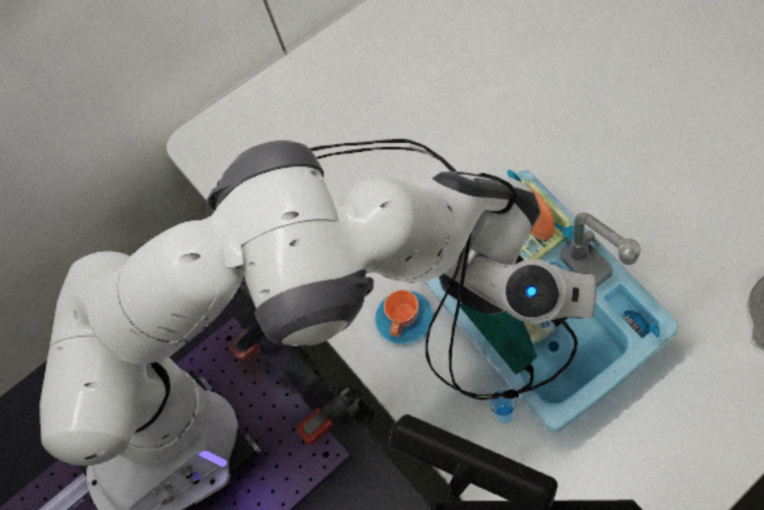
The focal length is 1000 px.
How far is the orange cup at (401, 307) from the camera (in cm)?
166.7
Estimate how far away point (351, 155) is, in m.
1.920
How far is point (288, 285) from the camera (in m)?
0.983
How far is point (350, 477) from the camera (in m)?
1.461
